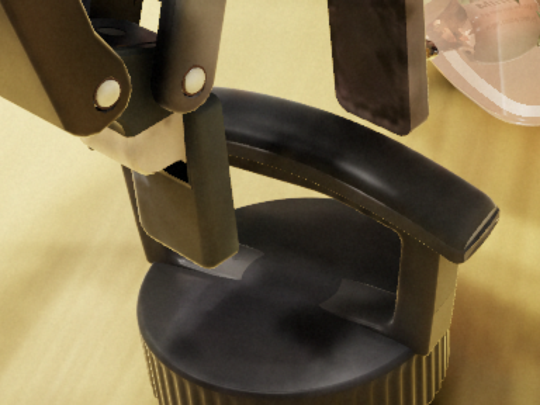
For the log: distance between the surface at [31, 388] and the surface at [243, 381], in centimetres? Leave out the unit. 6.0
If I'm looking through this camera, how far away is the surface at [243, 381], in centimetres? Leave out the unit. 28.7
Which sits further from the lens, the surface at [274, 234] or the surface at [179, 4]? surface at [274, 234]
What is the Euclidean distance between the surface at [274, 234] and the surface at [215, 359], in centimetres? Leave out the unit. 4.2
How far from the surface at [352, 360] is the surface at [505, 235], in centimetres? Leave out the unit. 7.9
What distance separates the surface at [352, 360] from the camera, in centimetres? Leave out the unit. 28.8
